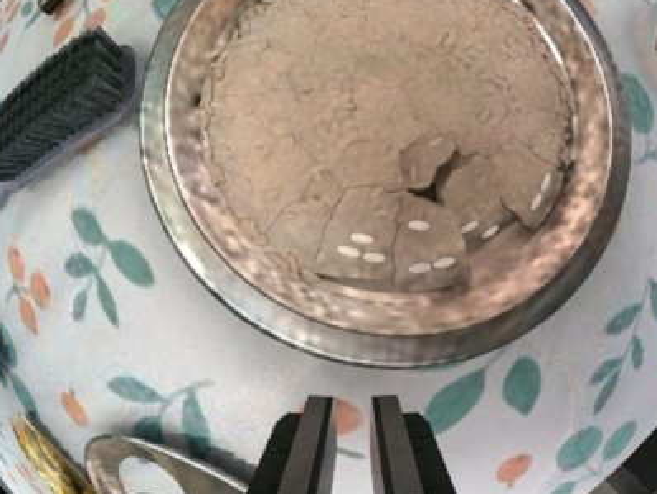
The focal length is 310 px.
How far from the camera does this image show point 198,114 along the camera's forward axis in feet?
0.24

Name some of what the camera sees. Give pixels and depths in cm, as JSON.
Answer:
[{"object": "brush", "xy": [18, 144], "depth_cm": 7.7}, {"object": "steel bowl", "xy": [576, 218], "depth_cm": 6.3}, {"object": "steel plate", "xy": [103, 473], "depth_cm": 12.2}]

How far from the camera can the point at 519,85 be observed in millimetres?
69

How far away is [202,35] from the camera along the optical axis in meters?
0.07

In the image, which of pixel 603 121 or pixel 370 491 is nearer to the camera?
pixel 603 121

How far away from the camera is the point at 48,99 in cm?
7.6

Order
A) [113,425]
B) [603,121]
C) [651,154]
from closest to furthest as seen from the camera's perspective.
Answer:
[603,121], [651,154], [113,425]

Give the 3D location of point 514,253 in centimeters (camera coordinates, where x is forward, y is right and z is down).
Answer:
(7.4, 4.9, 0.2)

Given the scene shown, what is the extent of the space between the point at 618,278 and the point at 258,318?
14.3 cm

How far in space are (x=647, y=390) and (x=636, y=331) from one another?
53 mm

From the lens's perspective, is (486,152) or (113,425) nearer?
(486,152)

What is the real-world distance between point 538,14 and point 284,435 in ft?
0.45

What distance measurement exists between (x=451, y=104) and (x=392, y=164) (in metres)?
0.02

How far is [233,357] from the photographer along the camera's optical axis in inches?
4.30

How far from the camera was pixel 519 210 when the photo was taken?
72mm

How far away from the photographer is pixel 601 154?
5.9 cm

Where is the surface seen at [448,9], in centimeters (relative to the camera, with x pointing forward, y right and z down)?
(6.8, 3.4, -7.0)

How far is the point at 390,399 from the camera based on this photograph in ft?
0.23
